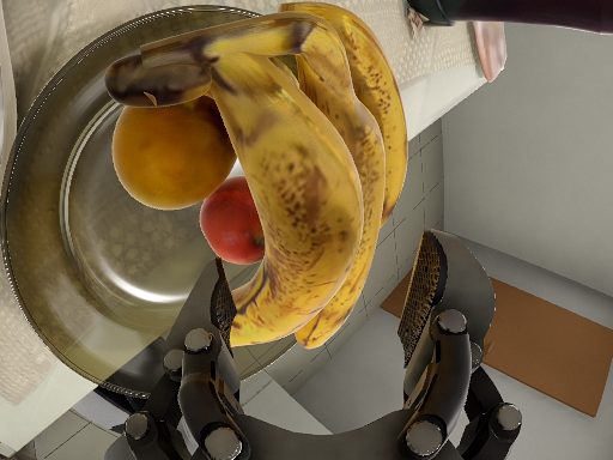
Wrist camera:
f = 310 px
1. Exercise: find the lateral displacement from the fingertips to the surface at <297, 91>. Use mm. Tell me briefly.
Maybe 9 millimetres to the left.
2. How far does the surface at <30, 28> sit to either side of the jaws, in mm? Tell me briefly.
Roughly 174 millimetres to the left for the surface at <30, 28>.
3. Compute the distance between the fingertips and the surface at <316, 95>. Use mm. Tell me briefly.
Around 67 millimetres, I'd say.
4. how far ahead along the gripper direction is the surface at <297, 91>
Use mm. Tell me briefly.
12 millimetres in the pointing direction.
